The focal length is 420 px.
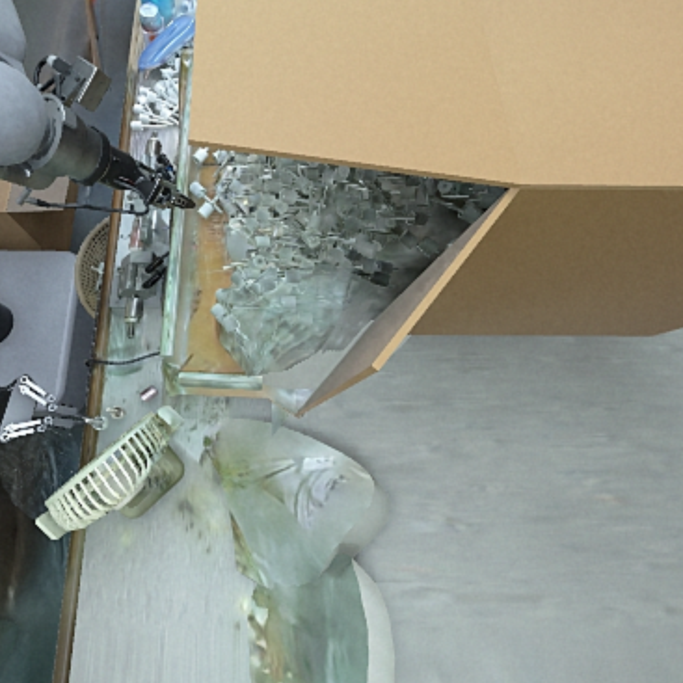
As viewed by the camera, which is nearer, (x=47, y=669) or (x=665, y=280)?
(x=665, y=280)

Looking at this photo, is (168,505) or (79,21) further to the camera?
(79,21)

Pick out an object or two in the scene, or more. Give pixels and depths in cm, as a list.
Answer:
- cream fan (125,466): 52.2 cm

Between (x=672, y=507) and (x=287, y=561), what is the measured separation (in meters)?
0.632

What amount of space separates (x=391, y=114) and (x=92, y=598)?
0.742 meters

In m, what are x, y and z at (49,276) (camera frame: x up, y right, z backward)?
(0.194, -0.871, -1.071)

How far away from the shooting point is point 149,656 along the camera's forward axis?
606 millimetres

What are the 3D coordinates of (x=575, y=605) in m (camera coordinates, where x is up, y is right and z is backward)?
(-0.386, 0.323, -0.776)

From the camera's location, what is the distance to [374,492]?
68.9 centimetres

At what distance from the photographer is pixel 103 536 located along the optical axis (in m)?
0.619

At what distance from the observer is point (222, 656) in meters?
0.632

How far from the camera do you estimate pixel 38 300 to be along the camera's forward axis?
1049 millimetres

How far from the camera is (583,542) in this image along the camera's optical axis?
0.803 metres

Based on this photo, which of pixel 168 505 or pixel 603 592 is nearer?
pixel 168 505

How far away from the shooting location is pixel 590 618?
77.7 cm

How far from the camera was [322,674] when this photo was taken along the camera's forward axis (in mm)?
624

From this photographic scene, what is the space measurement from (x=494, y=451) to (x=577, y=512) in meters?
0.150

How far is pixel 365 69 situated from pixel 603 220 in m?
0.221
